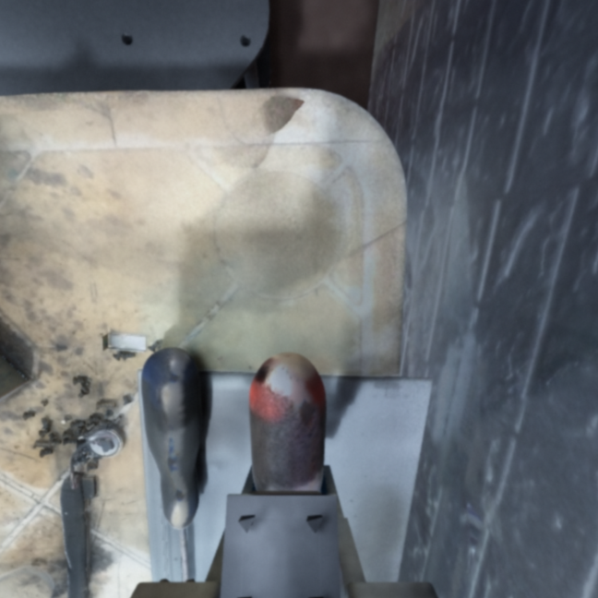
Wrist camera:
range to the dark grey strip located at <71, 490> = 7.8 inches.
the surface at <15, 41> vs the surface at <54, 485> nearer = The surface at <54, 485>.
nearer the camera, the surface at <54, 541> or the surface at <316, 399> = The surface at <316, 399>.
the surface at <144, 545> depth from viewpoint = 8.5 inches.
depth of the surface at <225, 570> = 2.8 inches.
